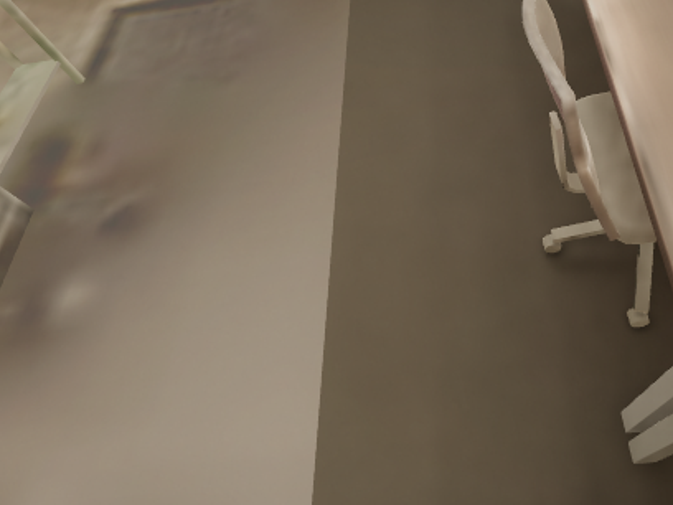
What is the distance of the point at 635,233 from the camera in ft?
3.48

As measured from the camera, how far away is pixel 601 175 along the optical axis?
1146mm

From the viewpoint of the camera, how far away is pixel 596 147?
1.19 meters

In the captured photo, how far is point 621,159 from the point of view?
114.8 centimetres

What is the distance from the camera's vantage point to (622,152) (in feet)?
3.79

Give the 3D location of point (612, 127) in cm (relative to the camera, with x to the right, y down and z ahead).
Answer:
(71.6, -32.3, 119.8)

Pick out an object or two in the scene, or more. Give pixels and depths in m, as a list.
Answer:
- white chair [591,119]: 1.231 m

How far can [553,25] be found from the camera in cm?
97.8

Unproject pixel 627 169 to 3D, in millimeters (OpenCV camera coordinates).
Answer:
(711, -203, 1130)

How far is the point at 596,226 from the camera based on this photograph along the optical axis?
57.28 inches

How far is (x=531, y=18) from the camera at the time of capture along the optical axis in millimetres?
862
